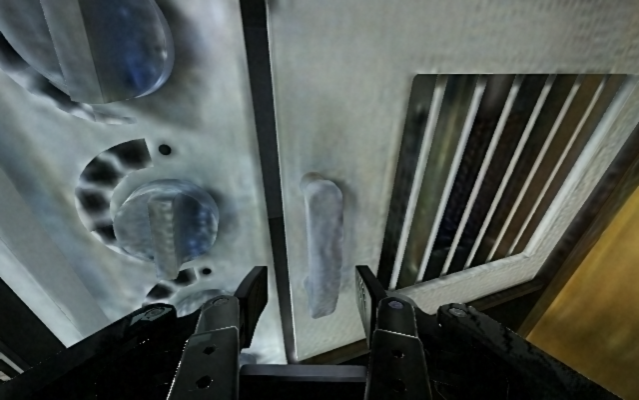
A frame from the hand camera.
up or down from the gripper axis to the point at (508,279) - down
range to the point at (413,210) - 17.8cm
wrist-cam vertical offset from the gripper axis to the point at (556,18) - 14.6cm up
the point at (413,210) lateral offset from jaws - 7.8cm to the right
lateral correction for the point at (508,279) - right
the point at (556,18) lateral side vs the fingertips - right
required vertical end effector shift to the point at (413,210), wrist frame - 3.3cm up
